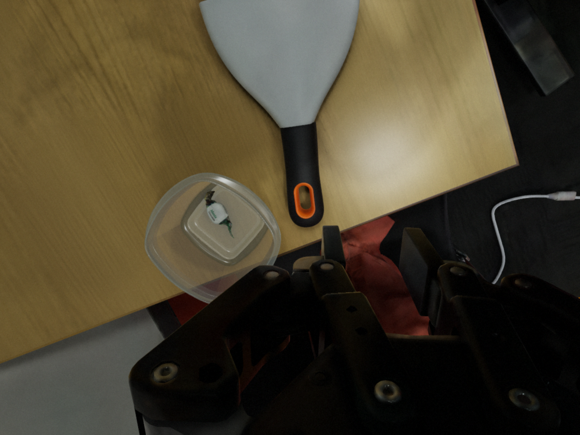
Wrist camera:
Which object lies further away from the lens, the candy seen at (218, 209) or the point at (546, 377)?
The candy seen at (218, 209), I'd say.
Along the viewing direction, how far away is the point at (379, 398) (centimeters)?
7 centimeters from the camera.
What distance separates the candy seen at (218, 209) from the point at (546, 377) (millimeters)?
345 millimeters or so.
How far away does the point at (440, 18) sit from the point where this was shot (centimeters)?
Maybe 35 centimeters.
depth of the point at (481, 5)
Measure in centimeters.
The point at (481, 5) sits about 91 centimeters away.
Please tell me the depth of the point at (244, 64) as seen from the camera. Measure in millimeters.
Somewhere near 350 millimeters.
